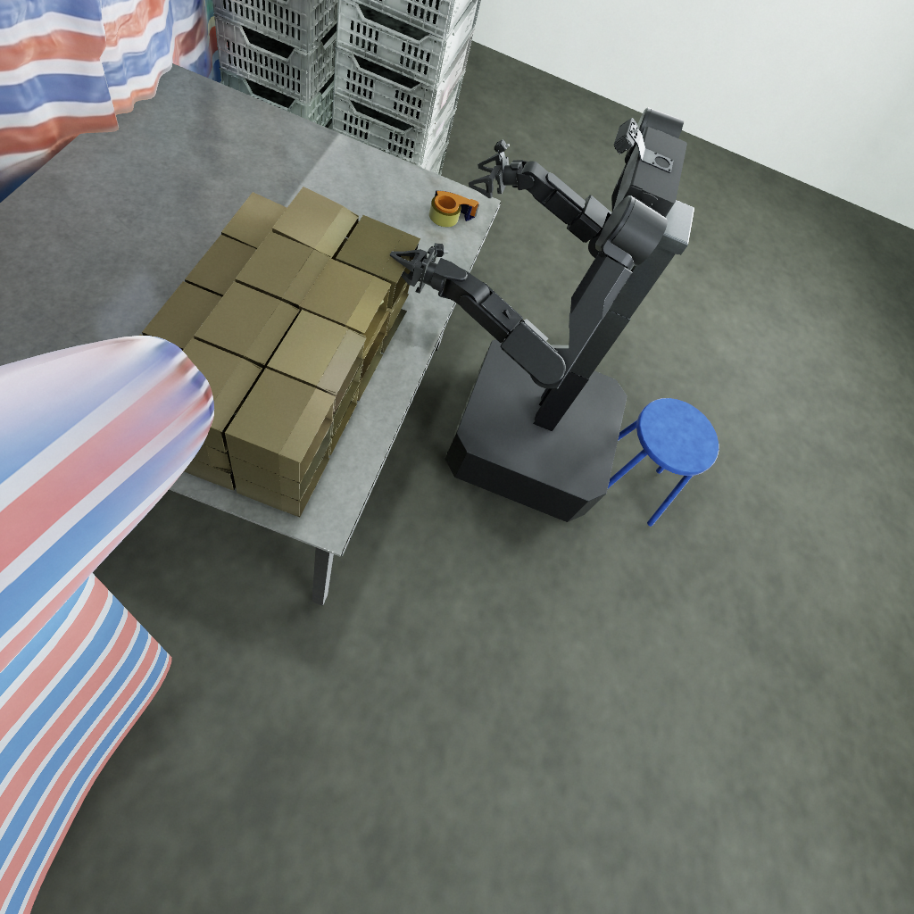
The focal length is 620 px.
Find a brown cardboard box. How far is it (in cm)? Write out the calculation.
Location: (356, 251)
Edge pixels: (345, 242), (402, 272)
Size in pixels = sqrt((402 - 345)^2 + (272 - 242)^2) = 64 px
True size ≈ 16.1 cm
Distance from the camera = focal length * true size / size in pixels = 620 * 16.1 / 64 = 156.0 cm
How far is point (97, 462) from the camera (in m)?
0.832
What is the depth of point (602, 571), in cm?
242.6
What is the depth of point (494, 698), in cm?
210.8
